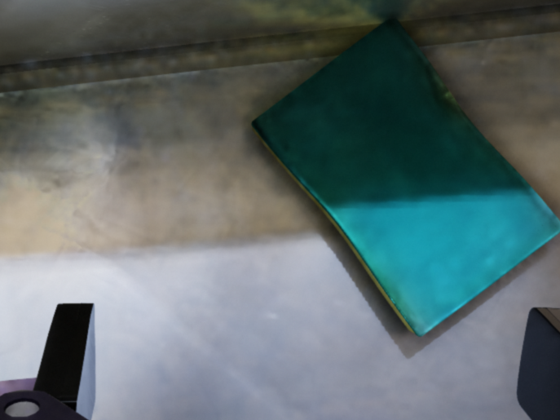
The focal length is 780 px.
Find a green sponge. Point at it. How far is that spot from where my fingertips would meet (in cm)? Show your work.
Where the fingertips would meet: at (297, 322), depth ≈ 17.2 cm
Green sponge: at (434, 219), depth ≈ 32.3 cm
Forward = object depth − fingertip depth = 32.3 − 17.2 = 15.1 cm
Right of the fingertips ≈ 8.1 cm
Down from the fingertips ≈ -2.1 cm
Total distance = √(forward² + right² + down²) = √(15.1² + 8.1² + (-2.1)²) = 17.3 cm
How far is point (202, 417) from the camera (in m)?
0.344
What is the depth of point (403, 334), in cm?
34.1
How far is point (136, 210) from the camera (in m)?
0.347
